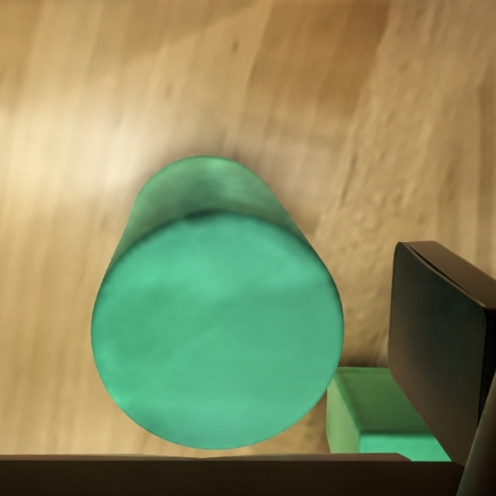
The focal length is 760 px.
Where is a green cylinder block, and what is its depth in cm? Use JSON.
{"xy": [216, 285], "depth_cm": 11.2}
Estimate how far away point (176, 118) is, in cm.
18.0
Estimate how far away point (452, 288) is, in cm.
9.4
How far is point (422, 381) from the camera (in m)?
0.10
